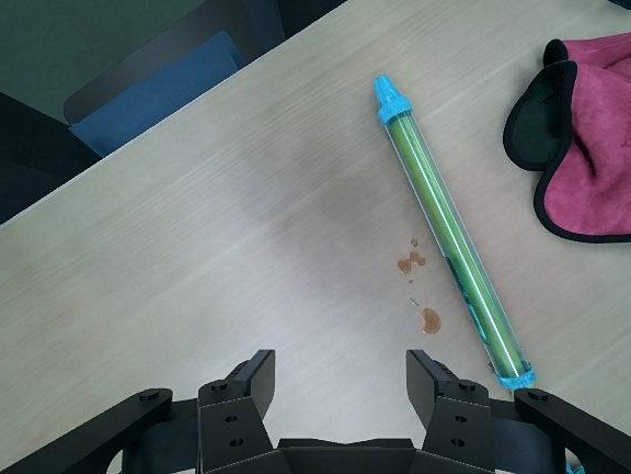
Prompt: the depth at the point at 85,316 (centimeters)?
Response: 28.4

Prompt: What depth would a depth sensor at the camera report for the point at 356,390 (centimeters)?
Response: 25.8

Prompt: Kindly provide the distance between the point at 539,343 and the point at 85,316. Report lengths in centimeters.
Response: 43.0

